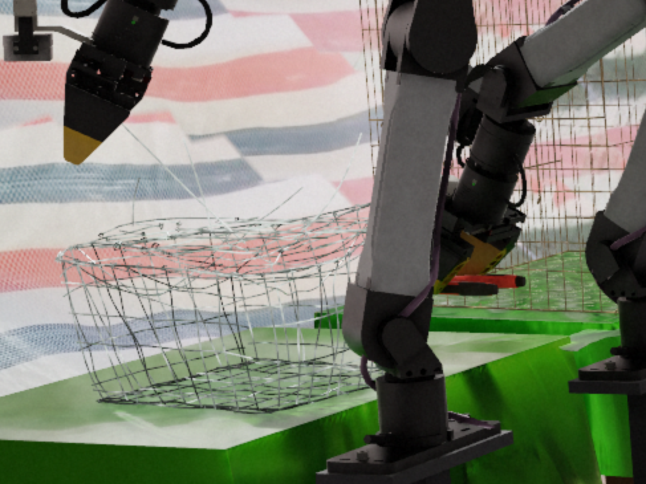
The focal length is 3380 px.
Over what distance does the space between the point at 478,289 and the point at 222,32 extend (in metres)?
1.058

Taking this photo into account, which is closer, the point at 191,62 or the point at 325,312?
the point at 325,312

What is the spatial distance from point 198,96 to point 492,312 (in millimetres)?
767

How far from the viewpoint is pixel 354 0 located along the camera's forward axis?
4.736m

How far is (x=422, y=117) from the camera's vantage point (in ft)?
9.752

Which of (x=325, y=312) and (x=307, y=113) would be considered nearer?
(x=325, y=312)

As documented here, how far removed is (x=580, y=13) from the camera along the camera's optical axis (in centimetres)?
338.2

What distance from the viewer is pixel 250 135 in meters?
4.510

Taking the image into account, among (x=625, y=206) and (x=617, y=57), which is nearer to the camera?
(x=625, y=206)

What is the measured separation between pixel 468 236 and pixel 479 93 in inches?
7.65

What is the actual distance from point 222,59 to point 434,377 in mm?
1524

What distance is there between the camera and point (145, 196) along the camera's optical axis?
429.1cm

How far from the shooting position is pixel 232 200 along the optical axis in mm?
4466

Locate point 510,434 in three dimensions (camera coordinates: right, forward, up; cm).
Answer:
(17.1, 309.1, -17.6)

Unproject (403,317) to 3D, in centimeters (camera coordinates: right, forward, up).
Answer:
(7.1, 297.2, -6.7)

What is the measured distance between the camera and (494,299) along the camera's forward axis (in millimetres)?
3901

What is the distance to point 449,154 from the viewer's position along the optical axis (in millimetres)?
3017
